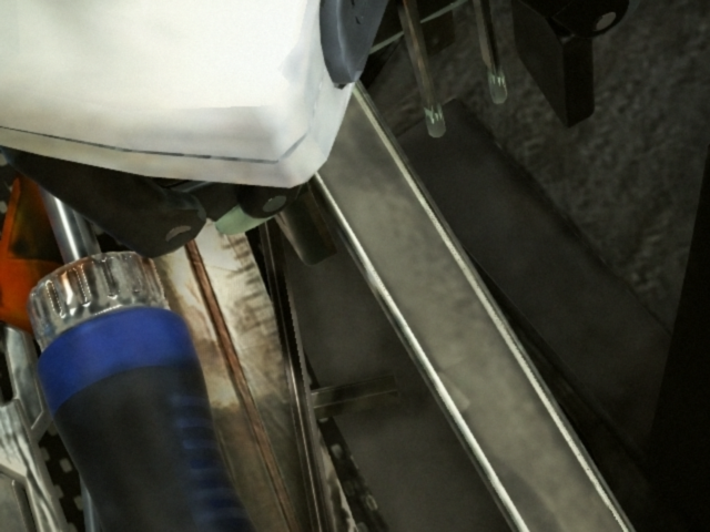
Q: Give the depth of point <608, 74> relative to the camera. In inches, please. Number only.
A: 50.9
Q: Which is closer to where the photo was taken from, point <438, 437> or point <381, 104>?
A: point <438, 437>
Q: What's the extra depth of point <586, 267> beyond point <536, 45> in inches? Number only.
A: 31.9
Q: Work out how far point <586, 267> is from point <536, 45>. In inches, please. Number only.
A: 32.3
Q: From this vantage point, how far off is point <564, 303> in inches? Number only.
A: 46.0
Q: How far back from the lens is point <600, 407> in inches? Number only.
A: 44.8
Q: Give an estimate of the distance between point <564, 303> and point <438, 437>. In inches, please. Number only.
A: 30.7
